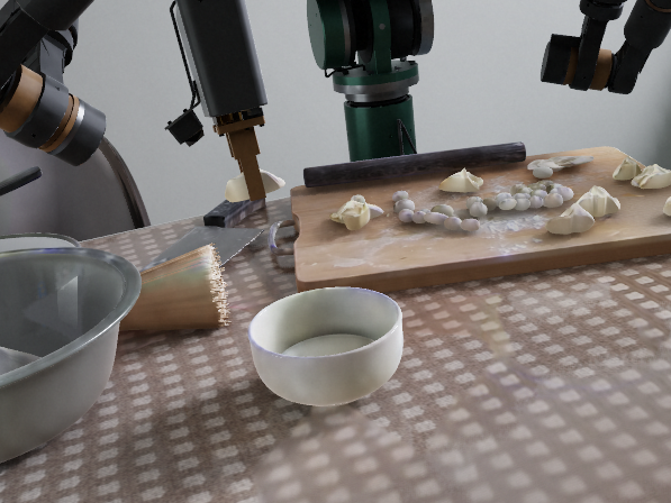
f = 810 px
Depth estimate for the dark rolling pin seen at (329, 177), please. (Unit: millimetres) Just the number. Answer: 954
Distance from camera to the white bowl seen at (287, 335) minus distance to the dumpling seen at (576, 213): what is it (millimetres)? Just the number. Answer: -127
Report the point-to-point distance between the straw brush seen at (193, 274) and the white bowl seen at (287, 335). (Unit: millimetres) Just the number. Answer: 116
